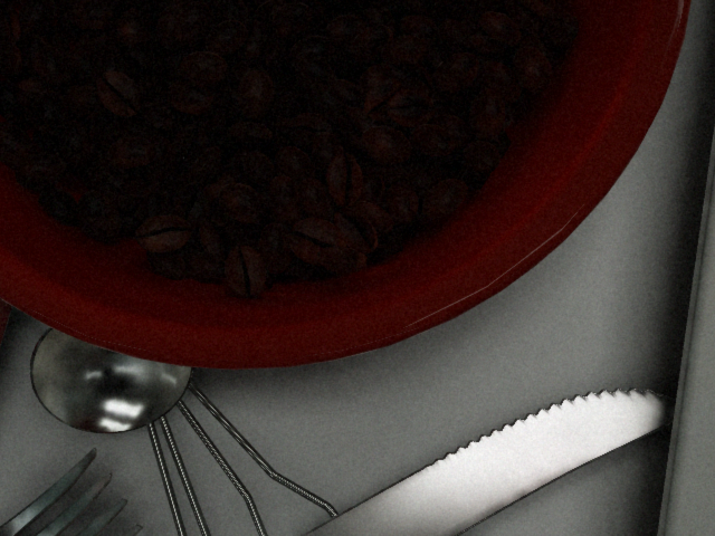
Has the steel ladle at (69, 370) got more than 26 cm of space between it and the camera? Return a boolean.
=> false
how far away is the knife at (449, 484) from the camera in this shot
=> ~17.3 cm
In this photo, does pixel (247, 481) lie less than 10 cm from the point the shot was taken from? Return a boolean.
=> false
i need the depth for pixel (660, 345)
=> ~18.0 cm
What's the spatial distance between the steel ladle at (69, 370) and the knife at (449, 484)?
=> ~8.9 cm
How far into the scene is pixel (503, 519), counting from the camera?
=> ~17.6 cm
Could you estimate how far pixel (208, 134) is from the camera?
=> ~19.0 cm
